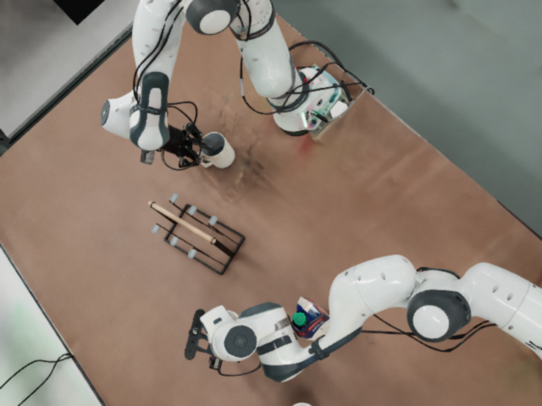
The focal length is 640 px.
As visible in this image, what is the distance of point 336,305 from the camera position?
1355mm

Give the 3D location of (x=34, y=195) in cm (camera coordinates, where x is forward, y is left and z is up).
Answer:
(216.7, 80.3, 2.4)

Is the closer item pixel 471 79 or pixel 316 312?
pixel 316 312

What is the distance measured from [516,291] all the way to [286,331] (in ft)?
1.653

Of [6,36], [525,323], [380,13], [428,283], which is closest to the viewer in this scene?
[525,323]

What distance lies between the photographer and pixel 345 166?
1887mm

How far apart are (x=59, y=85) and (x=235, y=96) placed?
1398 mm

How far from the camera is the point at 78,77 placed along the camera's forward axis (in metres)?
3.179

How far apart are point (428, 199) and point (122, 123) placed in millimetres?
861

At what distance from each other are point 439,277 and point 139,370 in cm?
96.3

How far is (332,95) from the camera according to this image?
1949mm

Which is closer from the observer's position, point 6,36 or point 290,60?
point 290,60

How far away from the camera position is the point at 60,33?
3.221 meters

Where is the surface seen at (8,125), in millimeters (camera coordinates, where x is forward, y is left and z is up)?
(3110, 1277, 377)

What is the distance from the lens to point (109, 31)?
3.135m

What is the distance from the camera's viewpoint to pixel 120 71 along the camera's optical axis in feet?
7.358

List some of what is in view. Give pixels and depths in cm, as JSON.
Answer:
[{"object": "black rack", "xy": [193, 252], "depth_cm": 176.7}]

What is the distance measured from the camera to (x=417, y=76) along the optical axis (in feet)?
9.004
